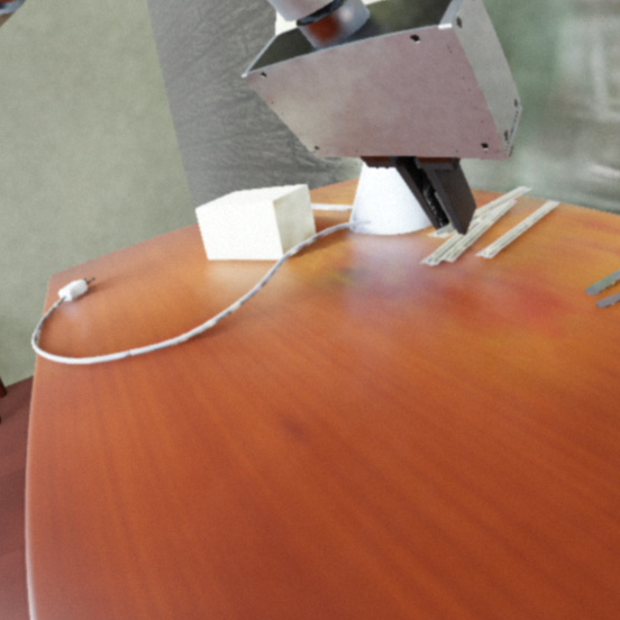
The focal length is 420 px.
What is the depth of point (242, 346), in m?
0.273
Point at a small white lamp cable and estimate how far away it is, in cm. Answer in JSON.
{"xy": [67, 293], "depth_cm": 43.4}
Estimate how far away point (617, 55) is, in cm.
29.9
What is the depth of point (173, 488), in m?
0.169
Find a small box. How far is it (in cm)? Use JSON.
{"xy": [276, 220], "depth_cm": 39.4}
